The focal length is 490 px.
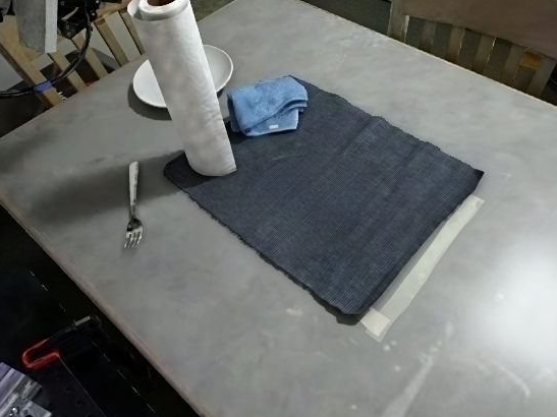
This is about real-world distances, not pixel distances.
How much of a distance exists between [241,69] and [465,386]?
2.366 feet

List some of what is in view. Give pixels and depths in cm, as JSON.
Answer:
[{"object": "silver fork", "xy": [133, 229], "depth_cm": 76.9}, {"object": "blue cloth", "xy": [264, 105], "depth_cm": 86.8}, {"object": "dark blue placemat", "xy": [394, 189], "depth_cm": 74.8}, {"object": "white paper towel roll", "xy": [179, 40], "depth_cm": 62.8}]

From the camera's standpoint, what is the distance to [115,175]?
2.787 feet

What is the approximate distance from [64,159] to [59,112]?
0.454 feet

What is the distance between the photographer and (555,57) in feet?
2.806

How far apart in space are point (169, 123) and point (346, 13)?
184.1 cm

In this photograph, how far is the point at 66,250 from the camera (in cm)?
76.1

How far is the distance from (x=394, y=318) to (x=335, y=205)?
0.663 feet

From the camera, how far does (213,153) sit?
77.1cm

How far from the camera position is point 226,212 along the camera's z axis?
76.4 centimetres

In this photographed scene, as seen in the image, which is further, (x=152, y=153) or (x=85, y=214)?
(x=152, y=153)

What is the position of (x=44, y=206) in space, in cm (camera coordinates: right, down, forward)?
(-38.1, -0.2, 82.3)

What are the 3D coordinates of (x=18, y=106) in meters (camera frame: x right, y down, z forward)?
(-0.800, -0.317, 1.565)

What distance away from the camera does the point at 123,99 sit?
38.53 inches

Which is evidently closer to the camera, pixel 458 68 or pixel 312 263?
pixel 312 263

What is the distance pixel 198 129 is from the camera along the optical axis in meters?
0.734

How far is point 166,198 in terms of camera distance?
2.633ft

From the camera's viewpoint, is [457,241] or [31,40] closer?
[31,40]
